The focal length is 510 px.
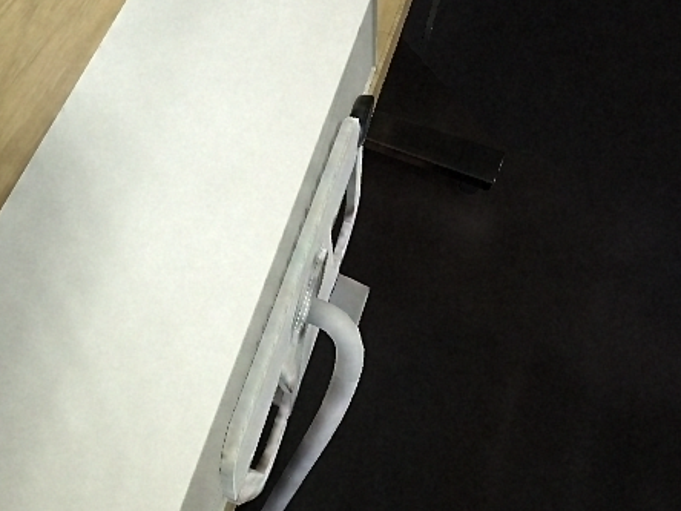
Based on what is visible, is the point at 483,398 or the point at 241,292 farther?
the point at 483,398

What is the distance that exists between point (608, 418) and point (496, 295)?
22.8cm

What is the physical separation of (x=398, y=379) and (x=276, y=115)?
2.672 feet

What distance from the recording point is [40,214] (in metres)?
0.117

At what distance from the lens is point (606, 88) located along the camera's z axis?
3.681ft

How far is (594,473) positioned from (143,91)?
3.015ft

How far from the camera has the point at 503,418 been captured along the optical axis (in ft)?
2.939

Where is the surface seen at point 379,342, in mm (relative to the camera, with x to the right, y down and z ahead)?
(45, 143, 922)

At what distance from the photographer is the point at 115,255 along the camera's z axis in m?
0.114

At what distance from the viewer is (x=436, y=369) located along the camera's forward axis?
91.4 centimetres

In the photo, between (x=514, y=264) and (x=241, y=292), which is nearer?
(x=241, y=292)

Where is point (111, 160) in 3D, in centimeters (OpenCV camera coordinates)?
(-6.2, -2.5, 12.3)

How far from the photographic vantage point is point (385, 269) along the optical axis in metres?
0.968

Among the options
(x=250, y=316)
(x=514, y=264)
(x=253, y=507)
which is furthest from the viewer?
(x=514, y=264)

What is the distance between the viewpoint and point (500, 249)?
99.3 cm

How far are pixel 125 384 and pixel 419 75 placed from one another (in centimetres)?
111.4

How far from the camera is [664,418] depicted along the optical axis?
0.914m

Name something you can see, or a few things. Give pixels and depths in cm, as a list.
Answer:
- white power strip box [112, 324]: 10.9 cm
